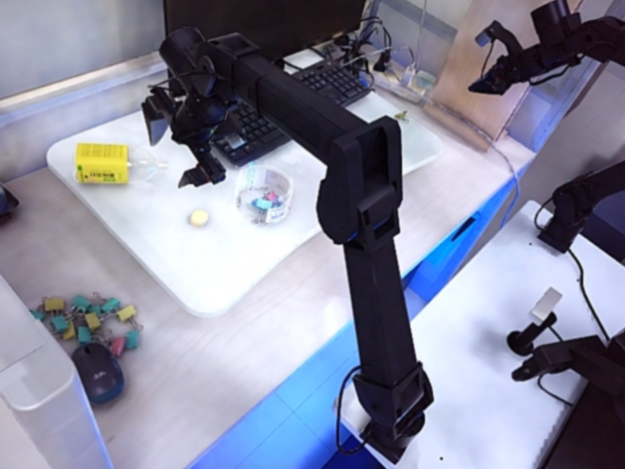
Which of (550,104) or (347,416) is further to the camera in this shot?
(550,104)

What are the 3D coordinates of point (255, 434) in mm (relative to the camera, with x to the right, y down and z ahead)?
(-164, 573, 1451)

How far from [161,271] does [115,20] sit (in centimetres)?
45.6

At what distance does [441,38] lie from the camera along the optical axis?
1.347 meters

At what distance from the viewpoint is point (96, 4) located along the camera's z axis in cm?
83.9

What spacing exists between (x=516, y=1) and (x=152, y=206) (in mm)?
854

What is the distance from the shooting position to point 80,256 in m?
0.847

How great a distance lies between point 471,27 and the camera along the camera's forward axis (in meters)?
1.151

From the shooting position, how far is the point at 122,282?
0.833 m

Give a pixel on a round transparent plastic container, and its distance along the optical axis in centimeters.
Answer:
(246, 207), 86.9 centimeters

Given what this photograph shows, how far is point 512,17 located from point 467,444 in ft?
2.847

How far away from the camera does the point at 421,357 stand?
33.04 inches

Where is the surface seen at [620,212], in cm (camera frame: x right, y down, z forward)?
(128.3, -9.1, 210.6)

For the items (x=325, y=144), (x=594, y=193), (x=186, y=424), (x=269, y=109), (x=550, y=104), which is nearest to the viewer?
(x=325, y=144)

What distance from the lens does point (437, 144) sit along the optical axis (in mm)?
1156

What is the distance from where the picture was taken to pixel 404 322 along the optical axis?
1.993 feet

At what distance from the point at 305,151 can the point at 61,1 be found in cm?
49.9

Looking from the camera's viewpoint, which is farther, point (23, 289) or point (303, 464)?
point (303, 464)
